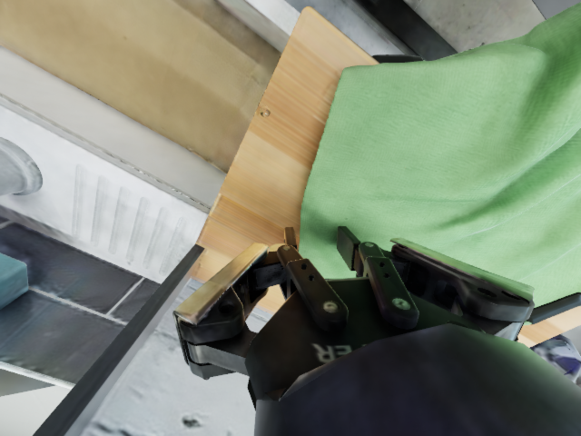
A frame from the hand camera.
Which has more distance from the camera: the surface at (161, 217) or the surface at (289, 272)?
The surface at (161, 217).
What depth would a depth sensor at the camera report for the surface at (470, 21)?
517 mm.
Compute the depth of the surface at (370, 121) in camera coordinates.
133 mm.
